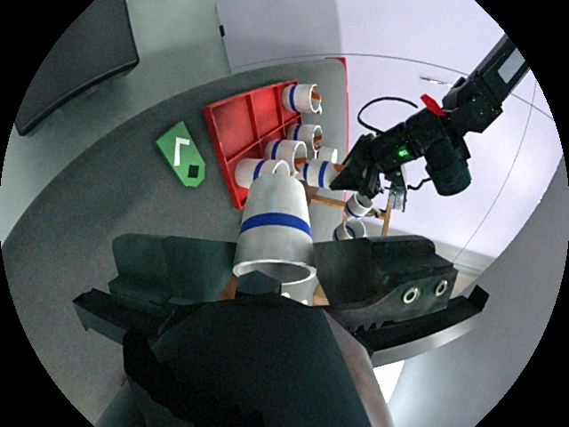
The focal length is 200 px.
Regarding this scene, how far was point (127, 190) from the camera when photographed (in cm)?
14.8

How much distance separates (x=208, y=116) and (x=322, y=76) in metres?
0.43

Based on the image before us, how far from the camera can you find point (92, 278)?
0.12m

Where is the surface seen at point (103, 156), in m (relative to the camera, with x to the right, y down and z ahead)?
(-0.172, -0.055, 0.125)

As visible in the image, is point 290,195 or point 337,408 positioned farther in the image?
point 290,195

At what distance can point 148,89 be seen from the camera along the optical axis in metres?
0.69

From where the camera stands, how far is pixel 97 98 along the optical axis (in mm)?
477

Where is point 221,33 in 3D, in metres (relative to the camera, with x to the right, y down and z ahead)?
(-0.421, -1.208, 0.879)

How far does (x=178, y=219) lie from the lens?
0.21 metres

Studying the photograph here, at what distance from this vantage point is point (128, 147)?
0.14 metres

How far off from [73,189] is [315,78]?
1.784 feet

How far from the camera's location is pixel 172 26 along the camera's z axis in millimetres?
607

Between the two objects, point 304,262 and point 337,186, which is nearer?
point 304,262

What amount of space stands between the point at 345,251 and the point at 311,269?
37mm

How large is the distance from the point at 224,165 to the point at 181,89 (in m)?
1.03

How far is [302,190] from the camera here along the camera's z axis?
0.14 metres

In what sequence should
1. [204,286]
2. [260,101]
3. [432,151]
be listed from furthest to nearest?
[260,101]
[432,151]
[204,286]
